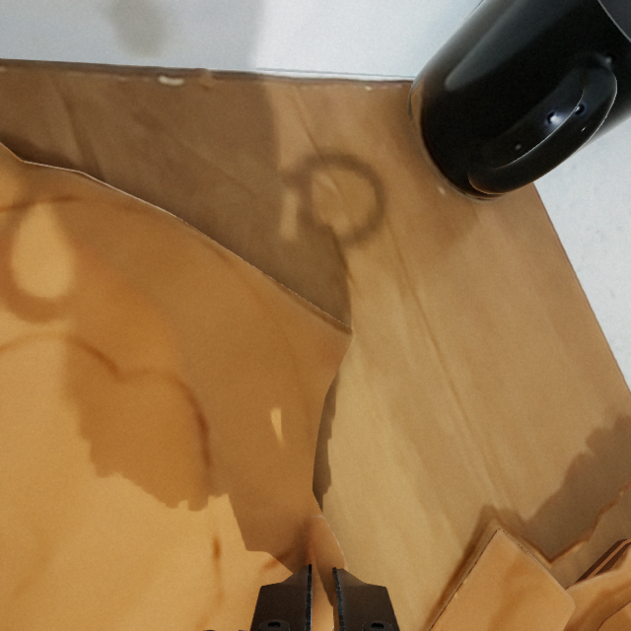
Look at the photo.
<question>Okay, the surface at (x=50, y=468) versus the surface at (x=497, y=99): which one's closer to the camera? Return JSON.</question>
<answer>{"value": "surface at (x=50, y=468)"}</answer>
<question>What is the depth separation between the surface at (x=64, y=614) and the surface at (x=19, y=184), the farther of the two in centimetres? Return JSON.</question>
<answer>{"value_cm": 3.0}</answer>
<question>depth from camera for the surface at (x=35, y=596)
Report lengths in centimetres. Return JSON.</question>
<answer>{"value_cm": 14.4}</answer>
<question>What's the depth to the surface at (x=47, y=593) in centimetres? Return JSON.</question>
<answer>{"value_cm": 14.5}</answer>
<question>So is the surface at (x=91, y=479) further from the camera than 30 centimetres, would you say? Return JSON.</question>
<answer>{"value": false}</answer>
